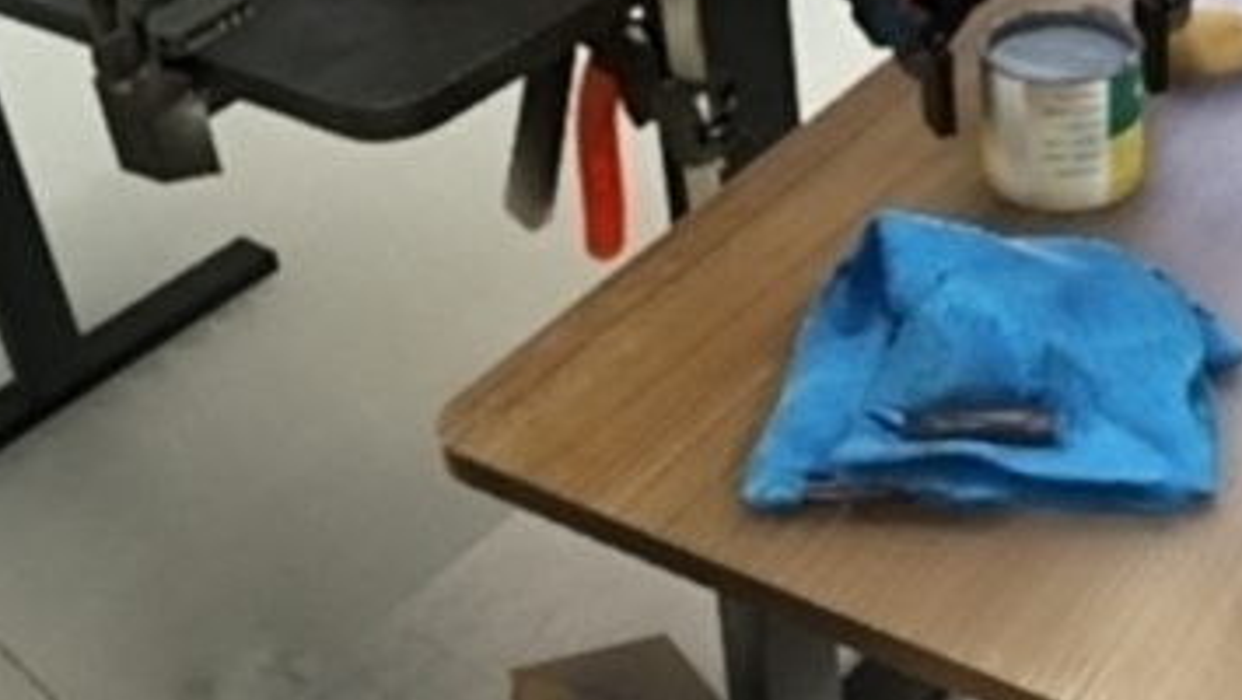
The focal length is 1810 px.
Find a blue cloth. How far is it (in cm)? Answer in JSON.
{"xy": [1075, 344], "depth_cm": 56.2}
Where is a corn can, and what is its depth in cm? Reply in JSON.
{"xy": [1068, 159], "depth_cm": 66.7}
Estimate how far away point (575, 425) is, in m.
0.621
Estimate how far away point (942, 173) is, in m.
0.719
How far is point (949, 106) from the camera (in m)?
0.675
